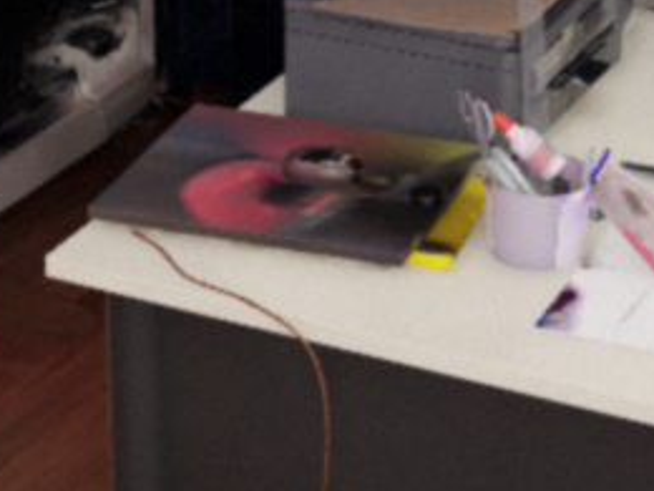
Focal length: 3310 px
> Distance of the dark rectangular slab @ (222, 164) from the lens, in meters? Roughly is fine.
3.8m.
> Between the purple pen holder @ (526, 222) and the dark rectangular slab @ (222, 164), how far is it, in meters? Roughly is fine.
0.4m.
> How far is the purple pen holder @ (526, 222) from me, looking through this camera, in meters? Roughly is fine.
3.6m.
